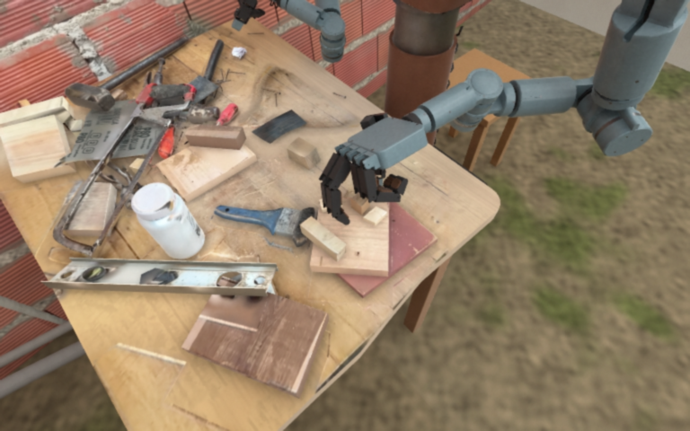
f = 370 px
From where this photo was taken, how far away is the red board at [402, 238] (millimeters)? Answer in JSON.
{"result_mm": 670}
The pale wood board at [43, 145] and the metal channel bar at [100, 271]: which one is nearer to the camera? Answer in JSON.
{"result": "metal channel bar"}
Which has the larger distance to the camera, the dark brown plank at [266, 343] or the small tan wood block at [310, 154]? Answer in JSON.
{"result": "small tan wood block"}
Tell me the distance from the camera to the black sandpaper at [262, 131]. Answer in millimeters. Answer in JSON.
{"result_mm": 856}
